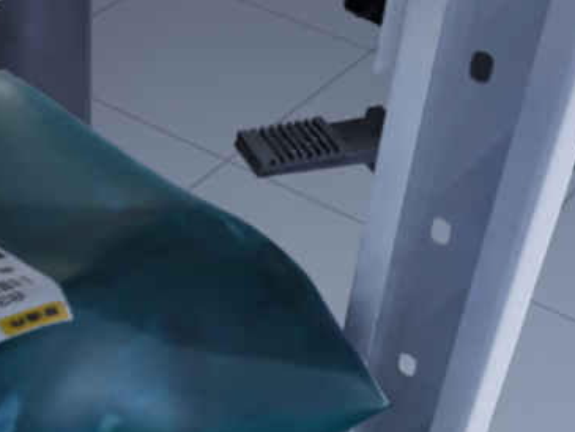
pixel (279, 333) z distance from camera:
339 mm
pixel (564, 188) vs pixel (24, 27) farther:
pixel (24, 27)
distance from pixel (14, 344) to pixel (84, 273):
38 mm
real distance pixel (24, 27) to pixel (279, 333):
887 mm
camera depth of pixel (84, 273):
314 mm
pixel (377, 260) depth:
359 mm
